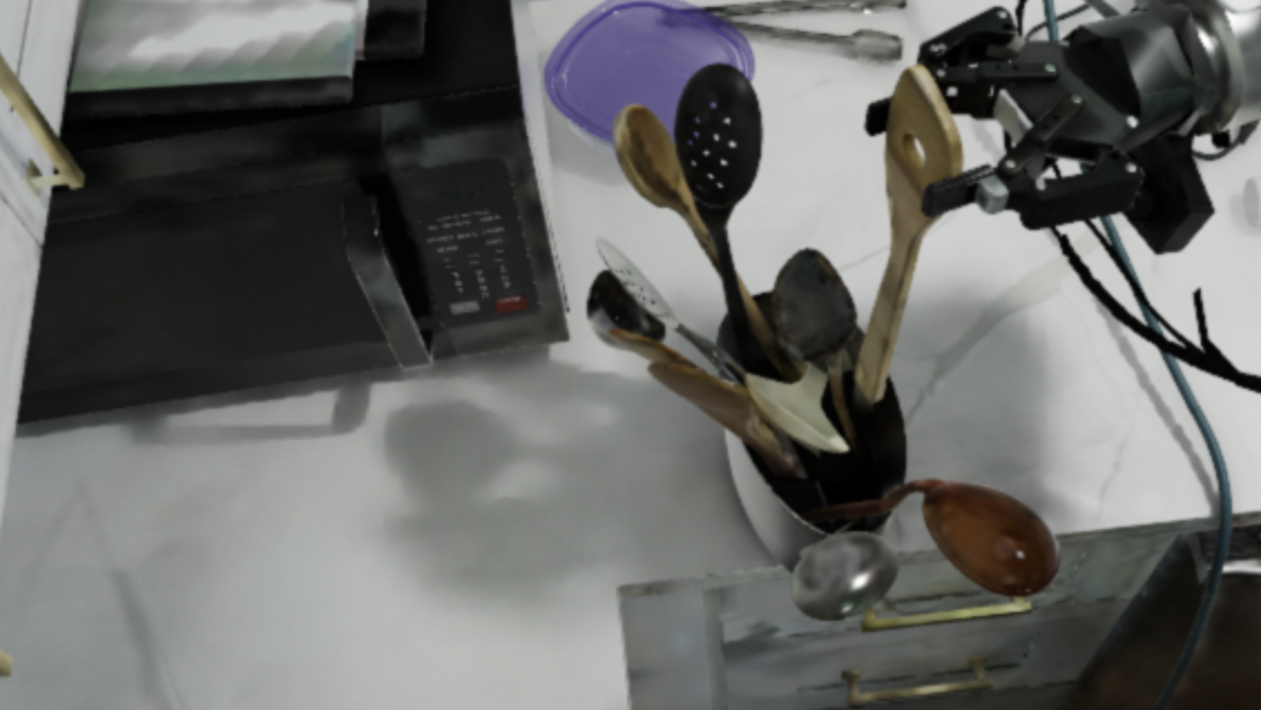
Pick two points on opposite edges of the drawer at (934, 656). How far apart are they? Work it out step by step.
True size ≈ 38.4 cm
Edges: (723, 677), (1102, 641)
Size in the image = sqrt((1102 - 723)^2 + (677 - 641)^2) = 381 px
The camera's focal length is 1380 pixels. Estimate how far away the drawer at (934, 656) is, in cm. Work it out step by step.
Depth = focal length * true size / size in the image = 1380 * 38.4 / 381 = 139.1 cm
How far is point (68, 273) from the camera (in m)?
1.011
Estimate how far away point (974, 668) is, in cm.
140.5
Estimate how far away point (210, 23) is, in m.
0.969
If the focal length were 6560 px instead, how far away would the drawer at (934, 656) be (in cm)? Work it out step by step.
Depth = focal length * true size / size in the image = 6560 * 38.4 / 381 = 661.2 cm
